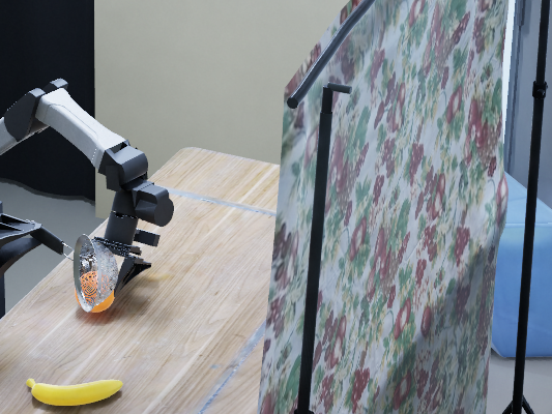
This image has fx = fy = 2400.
From the lens, the yellow banana at [62, 397] is about 4.28 m away.
From the lens, the silver sieve at [100, 297] is about 4.24 m away.
From the lens, pixel [169, 284] is about 4.71 m away.
From the lens, pixel [320, 125] is about 3.54 m away.
From the lens, pixel [403, 404] is about 4.54 m away.
